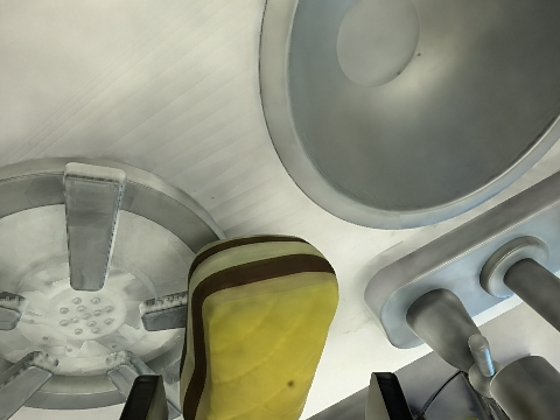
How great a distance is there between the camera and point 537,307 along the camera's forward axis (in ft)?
0.616

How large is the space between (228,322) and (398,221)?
115 mm

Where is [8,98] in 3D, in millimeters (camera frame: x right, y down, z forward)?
(-89, -37, 120)

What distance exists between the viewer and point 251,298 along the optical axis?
0.357ft

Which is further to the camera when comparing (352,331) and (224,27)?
(352,331)

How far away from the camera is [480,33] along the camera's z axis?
20.5 centimetres

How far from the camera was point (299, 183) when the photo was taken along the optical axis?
164 millimetres

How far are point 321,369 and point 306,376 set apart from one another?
0.125 m

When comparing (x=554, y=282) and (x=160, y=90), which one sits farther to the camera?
(x=554, y=282)

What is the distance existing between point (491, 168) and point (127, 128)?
17.8cm

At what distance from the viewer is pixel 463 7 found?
0.662ft

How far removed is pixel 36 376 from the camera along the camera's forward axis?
14.9 cm

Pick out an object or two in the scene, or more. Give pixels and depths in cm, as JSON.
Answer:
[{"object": "yellow sponge cake slice", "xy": [247, 357], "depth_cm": 11.2}, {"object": "tap knob", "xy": [462, 335], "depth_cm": 18.4}]

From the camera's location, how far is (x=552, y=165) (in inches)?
8.05

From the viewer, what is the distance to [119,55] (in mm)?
123

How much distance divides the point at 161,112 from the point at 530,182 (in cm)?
19.2

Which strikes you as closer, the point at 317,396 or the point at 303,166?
the point at 303,166

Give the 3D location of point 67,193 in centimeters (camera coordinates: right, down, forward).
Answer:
(-6.6, -0.5, 11.4)
